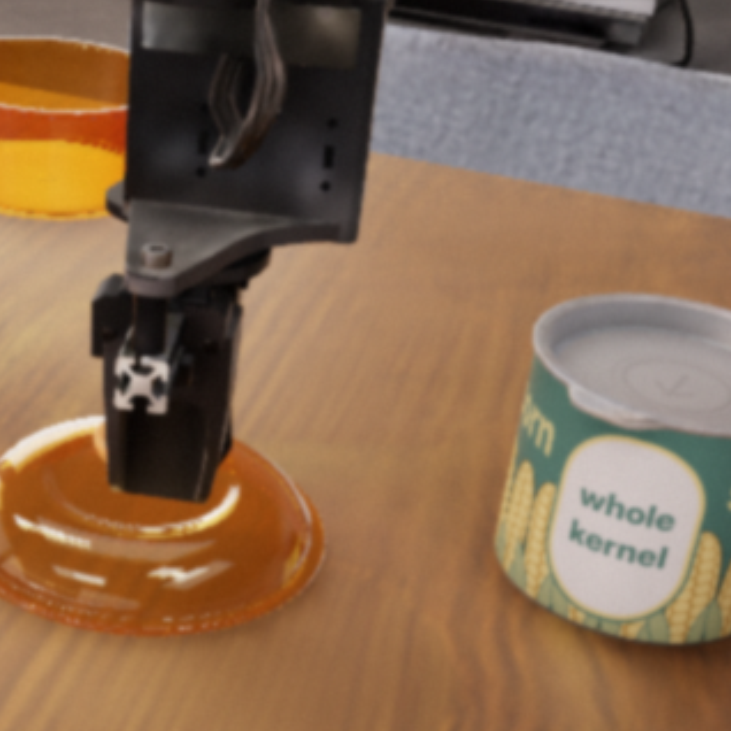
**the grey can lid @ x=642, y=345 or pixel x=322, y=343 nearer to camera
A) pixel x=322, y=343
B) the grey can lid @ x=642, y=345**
B

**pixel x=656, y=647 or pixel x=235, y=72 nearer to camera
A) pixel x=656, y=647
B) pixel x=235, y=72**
B

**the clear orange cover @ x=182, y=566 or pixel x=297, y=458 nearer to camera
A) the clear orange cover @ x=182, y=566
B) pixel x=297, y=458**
A

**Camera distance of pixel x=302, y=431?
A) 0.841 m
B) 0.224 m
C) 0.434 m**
C

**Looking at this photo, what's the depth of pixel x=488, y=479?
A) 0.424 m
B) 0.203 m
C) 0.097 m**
A

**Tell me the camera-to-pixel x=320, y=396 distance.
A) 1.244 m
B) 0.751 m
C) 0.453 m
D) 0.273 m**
C

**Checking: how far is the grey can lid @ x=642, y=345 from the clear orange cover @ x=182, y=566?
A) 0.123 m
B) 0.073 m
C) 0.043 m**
A

